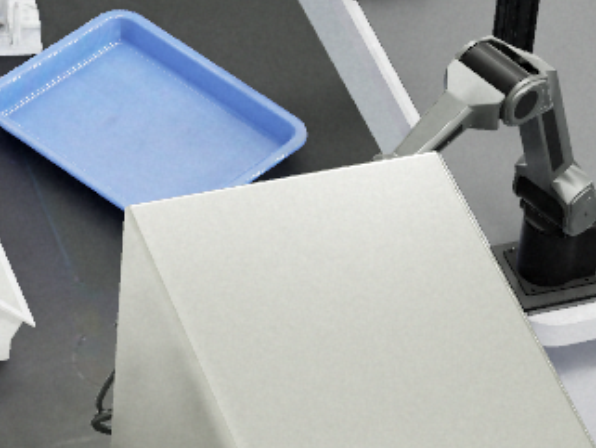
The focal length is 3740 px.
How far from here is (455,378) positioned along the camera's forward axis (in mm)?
3329

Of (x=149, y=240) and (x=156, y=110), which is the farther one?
(x=156, y=110)

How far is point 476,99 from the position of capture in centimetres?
412.1

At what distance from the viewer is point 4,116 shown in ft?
15.066

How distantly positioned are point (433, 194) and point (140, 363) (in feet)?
1.040

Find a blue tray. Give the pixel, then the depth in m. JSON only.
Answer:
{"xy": [80, 110], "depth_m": 4.660}

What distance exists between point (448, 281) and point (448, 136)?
718 mm

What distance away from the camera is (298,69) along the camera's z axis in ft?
15.592

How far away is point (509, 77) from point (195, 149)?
2.010ft

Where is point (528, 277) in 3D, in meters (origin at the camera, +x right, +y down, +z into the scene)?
(0.275, 0.064, 4.467)

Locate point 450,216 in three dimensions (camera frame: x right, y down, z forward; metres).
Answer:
(0.142, -0.007, 3.482)

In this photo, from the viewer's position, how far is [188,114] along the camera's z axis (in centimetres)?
467.0

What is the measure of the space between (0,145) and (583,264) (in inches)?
28.91

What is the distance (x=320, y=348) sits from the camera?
10.968 feet

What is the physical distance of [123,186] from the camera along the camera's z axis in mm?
4564

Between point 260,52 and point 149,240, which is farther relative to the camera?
point 260,52

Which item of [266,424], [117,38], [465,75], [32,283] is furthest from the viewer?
[117,38]

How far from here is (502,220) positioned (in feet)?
14.974
